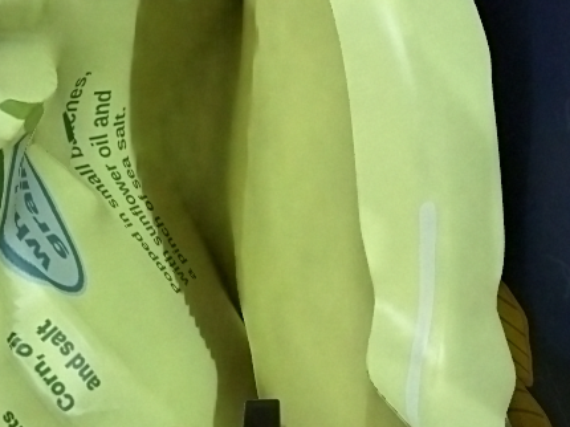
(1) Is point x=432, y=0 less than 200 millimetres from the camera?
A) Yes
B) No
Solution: A) Yes
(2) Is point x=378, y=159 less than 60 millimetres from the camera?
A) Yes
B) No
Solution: B) No
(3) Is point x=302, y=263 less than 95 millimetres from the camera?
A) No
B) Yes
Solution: A) No
